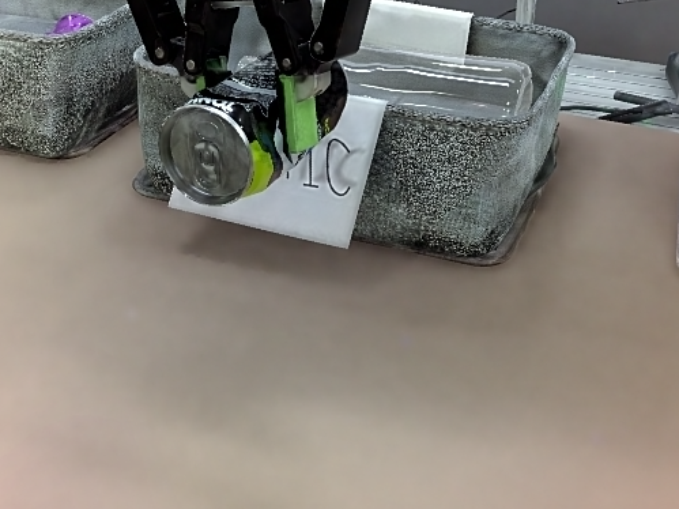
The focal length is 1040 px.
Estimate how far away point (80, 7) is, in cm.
100.7
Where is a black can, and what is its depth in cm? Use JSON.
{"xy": [230, 163], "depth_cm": 48.3}
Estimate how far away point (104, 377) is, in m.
0.585
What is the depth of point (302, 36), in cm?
49.5
